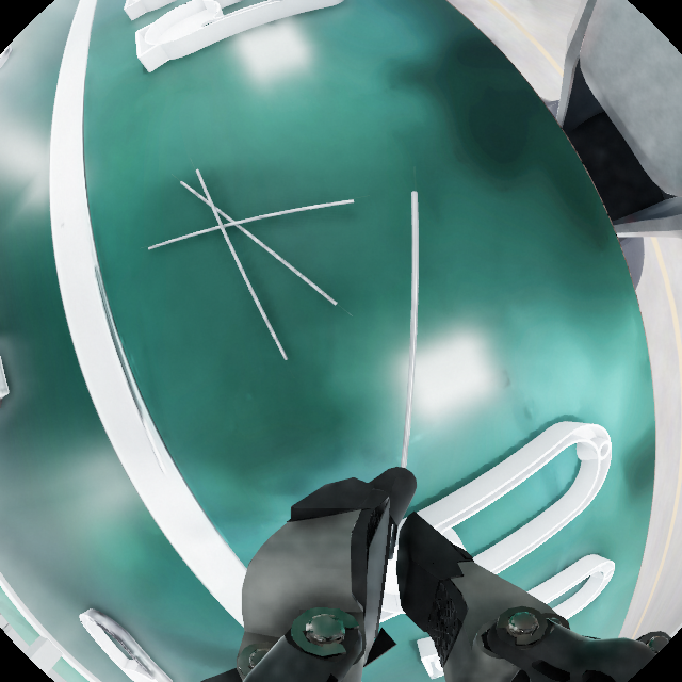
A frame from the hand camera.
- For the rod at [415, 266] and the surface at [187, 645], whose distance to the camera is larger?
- The surface at [187, 645].
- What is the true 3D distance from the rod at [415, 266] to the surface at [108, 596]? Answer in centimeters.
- 35.0 cm.
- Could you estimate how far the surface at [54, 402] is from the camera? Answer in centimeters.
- 14.4 cm.
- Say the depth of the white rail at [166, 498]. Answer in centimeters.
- 13.5 cm.
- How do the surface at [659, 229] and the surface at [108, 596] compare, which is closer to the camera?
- The surface at [108, 596].
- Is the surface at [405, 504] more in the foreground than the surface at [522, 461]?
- Yes.
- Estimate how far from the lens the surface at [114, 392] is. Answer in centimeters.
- 13.3 cm.
